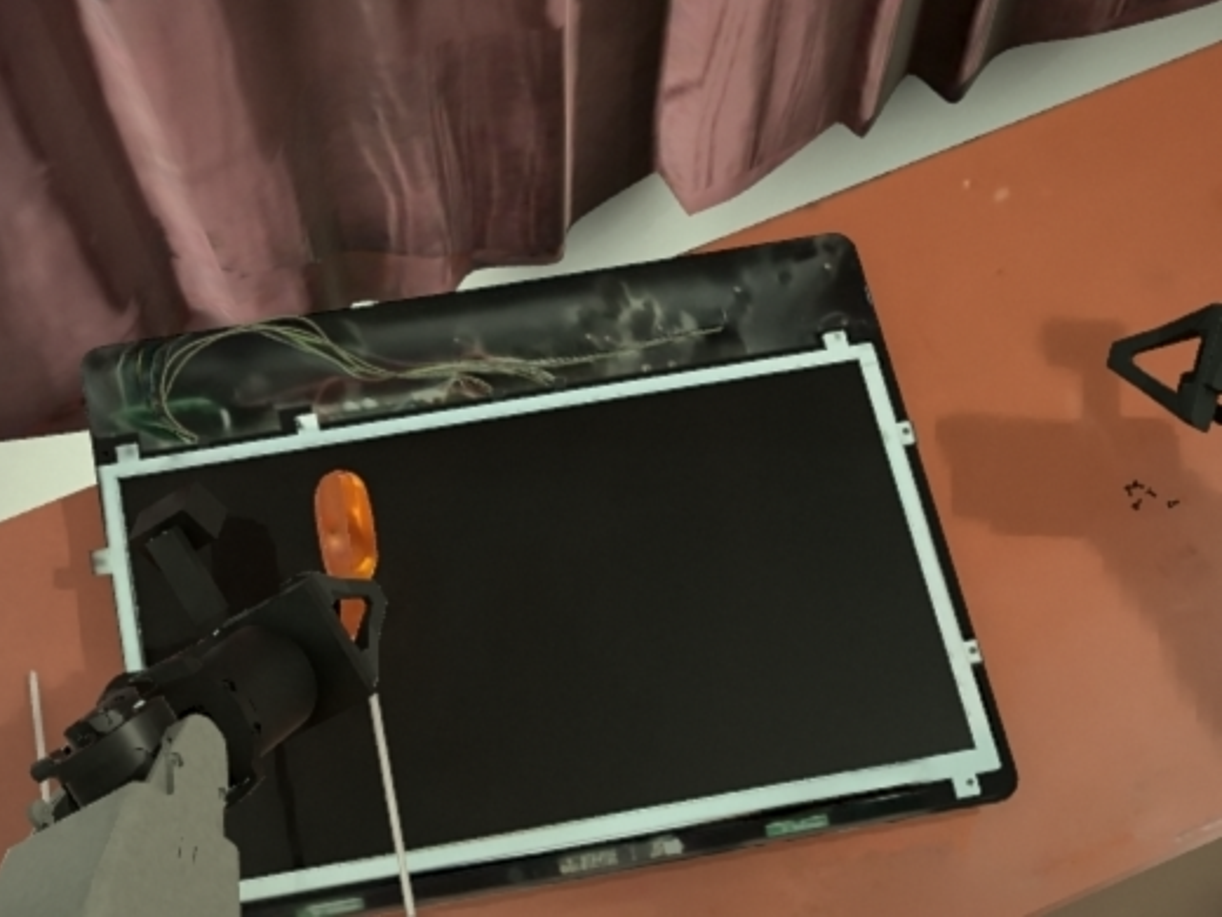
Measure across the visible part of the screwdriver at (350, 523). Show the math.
True size ≈ 3.0 cm
Opposite edges: (317, 528), (373, 521)
Size in the image = √((373 − 317)² + (528 − 521)²) = 56 px
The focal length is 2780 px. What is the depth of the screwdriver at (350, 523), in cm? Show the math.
Depth = focal length × true size / size in the image = 2780 × 3.0 / 56 = 148.9 cm
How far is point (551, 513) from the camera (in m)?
1.596
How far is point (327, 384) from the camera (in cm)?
164.3
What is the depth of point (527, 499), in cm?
160.0
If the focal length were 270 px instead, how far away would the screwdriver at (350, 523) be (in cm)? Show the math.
Depth = focal length × true size / size in the image = 270 × 3.0 / 56 = 14.5 cm
